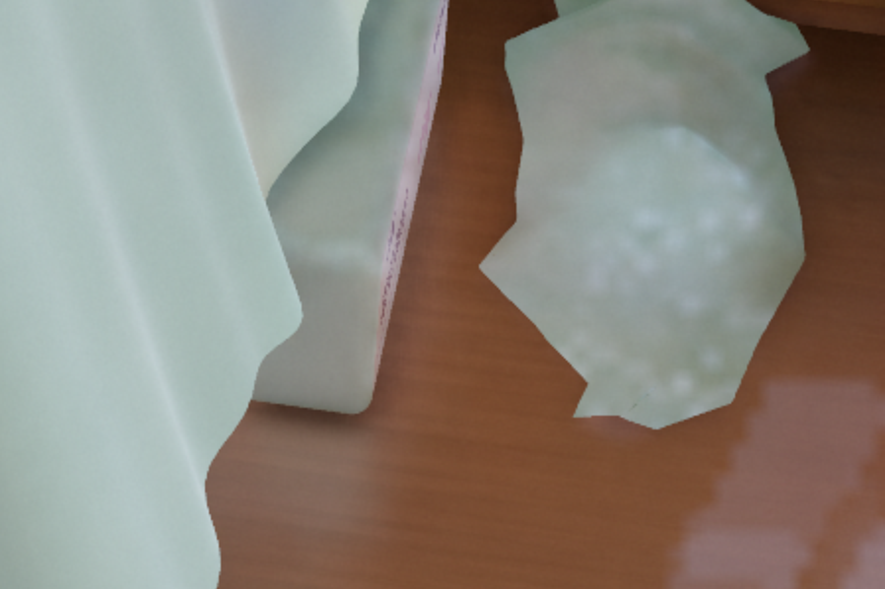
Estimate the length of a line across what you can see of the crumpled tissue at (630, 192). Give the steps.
Actual size ≈ 7.5 cm
Opposite edges: (518, 179), (800, 212)
Size in the image = sqrt((800 - 518)^2 + (212 - 179)^2) = 284 px
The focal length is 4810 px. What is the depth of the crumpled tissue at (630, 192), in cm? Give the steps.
Distance from the camera = focal length * actual size / size in the image = 4810 * 7.5 / 284 = 127.0 cm
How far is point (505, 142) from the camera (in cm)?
129.9
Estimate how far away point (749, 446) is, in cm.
121.4
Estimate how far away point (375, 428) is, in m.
1.215
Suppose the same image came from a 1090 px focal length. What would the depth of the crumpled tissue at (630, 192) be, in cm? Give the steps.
Distance from the camera = focal length * actual size / size in the image = 1090 * 7.5 / 284 = 28.8 cm
